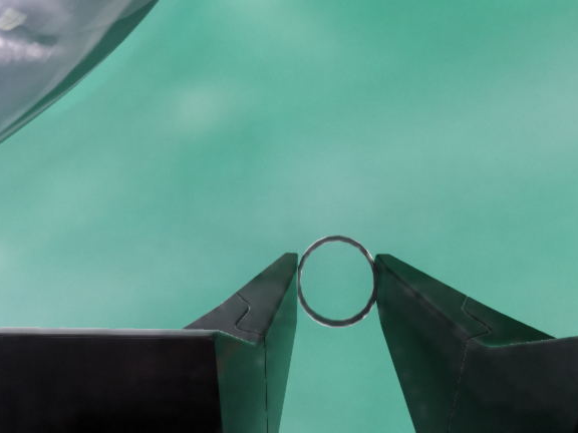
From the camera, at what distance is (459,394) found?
6.0 cm

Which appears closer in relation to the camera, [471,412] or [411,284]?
[471,412]

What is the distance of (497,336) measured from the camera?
5.7 centimetres

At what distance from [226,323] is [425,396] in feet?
0.146

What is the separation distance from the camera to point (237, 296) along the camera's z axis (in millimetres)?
74

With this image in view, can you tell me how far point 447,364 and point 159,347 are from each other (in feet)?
0.171

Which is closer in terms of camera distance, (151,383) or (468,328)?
(151,383)

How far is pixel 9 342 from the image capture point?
36 millimetres

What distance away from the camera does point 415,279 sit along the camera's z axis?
0.084 meters

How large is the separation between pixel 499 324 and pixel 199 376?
5.3cm

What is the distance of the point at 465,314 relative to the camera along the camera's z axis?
6.5 cm

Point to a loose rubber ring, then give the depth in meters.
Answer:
[331, 322], 0.108 meters

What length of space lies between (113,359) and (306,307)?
7.6cm

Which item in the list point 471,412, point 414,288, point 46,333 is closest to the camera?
point 46,333

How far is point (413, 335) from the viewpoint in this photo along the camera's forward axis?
7.7cm

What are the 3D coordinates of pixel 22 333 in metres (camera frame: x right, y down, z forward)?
(-0.026, 0.012, 0.036)

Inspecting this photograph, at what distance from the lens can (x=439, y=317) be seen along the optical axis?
6.6 cm

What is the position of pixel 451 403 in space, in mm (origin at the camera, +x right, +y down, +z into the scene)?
(29, 34, 62)
